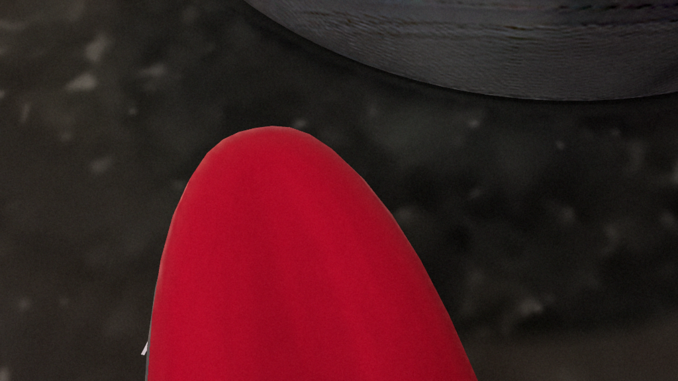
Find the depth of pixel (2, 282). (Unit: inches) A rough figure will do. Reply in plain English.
Measured from the camera, pixel (2, 282) is 8 inches away.
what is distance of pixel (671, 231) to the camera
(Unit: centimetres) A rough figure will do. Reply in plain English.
From the viewpoint of this photo, pixel (671, 231) is 20 centimetres away.
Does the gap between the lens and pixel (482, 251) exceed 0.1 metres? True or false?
True
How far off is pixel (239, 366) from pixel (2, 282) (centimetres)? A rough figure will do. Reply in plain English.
As the crow flies, pixel (2, 282) to pixel (239, 366) is 13 centimetres.
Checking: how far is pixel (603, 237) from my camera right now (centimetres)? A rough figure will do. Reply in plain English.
In camera coordinates, pixel (603, 237) has a depth of 20 centimetres.
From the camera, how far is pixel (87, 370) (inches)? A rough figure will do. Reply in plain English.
The distance from the camera to pixel (87, 370) is 7 inches.
